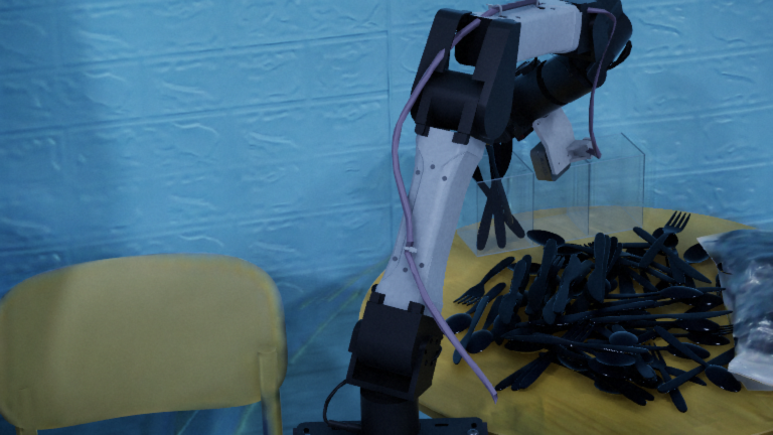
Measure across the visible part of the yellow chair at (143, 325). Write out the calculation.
Real size ≈ 19.2 cm
Opposite edges: (143, 255), (143, 413)
Size in pixels = 413 − 255 = 158 px
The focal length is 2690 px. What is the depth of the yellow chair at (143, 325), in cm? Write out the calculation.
Distance from the camera = focal length × real size / size in pixels = 2690 × 19.2 / 158 = 326.9 cm
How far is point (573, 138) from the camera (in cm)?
317.0
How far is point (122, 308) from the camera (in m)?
3.201
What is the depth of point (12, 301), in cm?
313.3
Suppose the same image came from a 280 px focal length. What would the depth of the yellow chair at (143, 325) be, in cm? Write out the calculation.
Distance from the camera = focal length × real size / size in pixels = 280 × 19.2 / 158 = 34.0 cm
